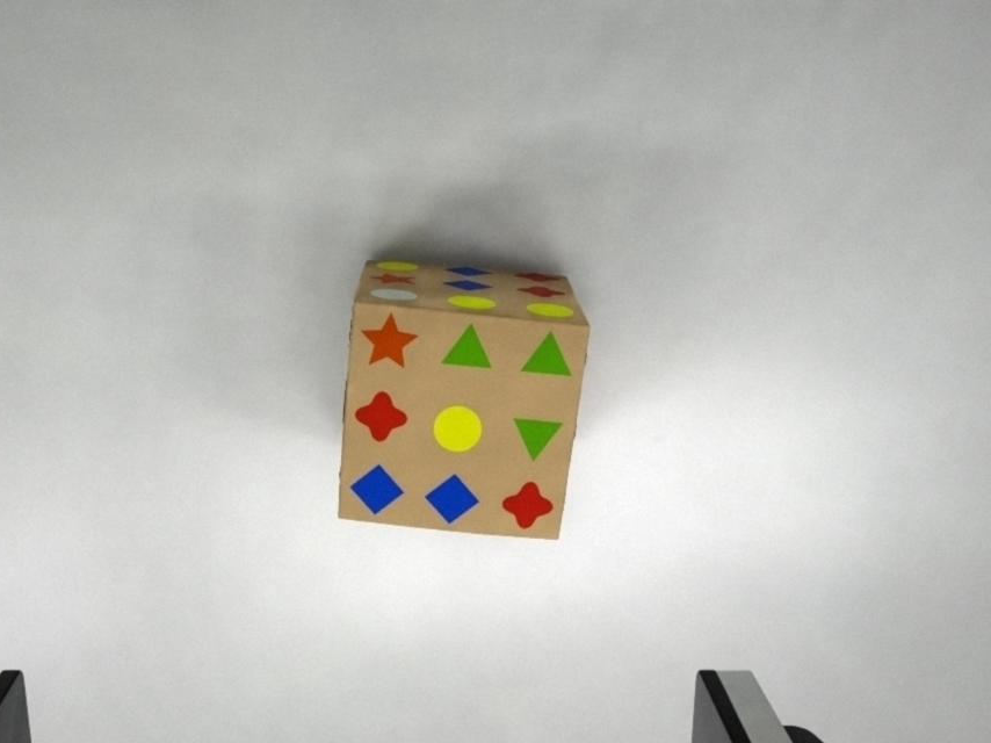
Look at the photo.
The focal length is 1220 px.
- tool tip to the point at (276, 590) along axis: 17.5 cm
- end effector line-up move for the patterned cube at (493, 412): right 2.6 cm / up 0.6 cm
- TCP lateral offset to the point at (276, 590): left 3.1 cm
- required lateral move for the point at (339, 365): left
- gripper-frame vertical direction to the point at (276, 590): down
